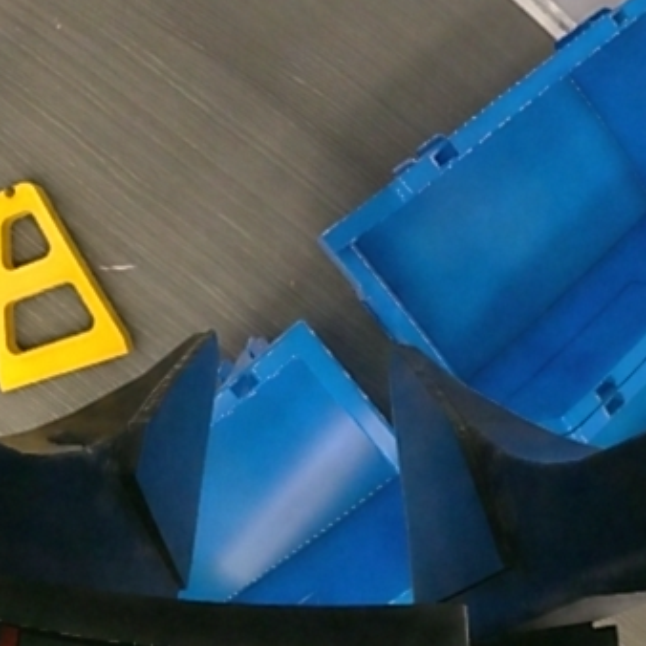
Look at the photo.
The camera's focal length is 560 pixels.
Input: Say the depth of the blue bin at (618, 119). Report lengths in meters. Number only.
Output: 0.339
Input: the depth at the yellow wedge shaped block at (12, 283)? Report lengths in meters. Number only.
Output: 0.318
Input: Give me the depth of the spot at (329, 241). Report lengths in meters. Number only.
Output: 0.287
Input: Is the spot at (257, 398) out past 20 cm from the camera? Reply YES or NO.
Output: YES
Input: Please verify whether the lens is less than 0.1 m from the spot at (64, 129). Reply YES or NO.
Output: NO
